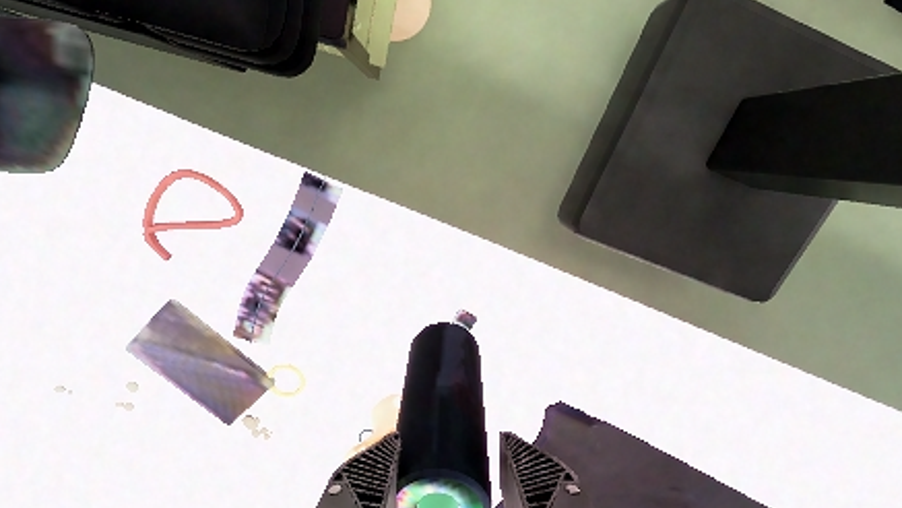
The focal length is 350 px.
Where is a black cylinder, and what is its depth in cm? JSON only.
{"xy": [446, 465], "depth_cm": 14.1}
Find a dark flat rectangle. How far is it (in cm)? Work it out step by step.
Position in the image: (159, 341)
Edges: (147, 322), (251, 405)
Span in the image = √((251 - 147)² + (405 - 322)²) = 133 px
Actual span ≈ 14.1 cm
Distance = focal length · actual span / span in the image = 350 · 14.1 / 133 = 37.1 cm
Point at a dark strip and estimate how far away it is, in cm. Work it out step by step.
Position in the image: (265, 306)
Edges: (268, 251), (305, 269)
Span in the image = √((305 - 268)² + (269 - 251)²) = 41 px
Actual span ≈ 4.1 cm
Distance = focal length · actual span / span in the image = 350 · 4.1 / 41 = 35.0 cm
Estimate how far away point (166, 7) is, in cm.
45.2
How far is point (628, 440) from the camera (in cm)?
41.7
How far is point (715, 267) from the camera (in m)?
0.87
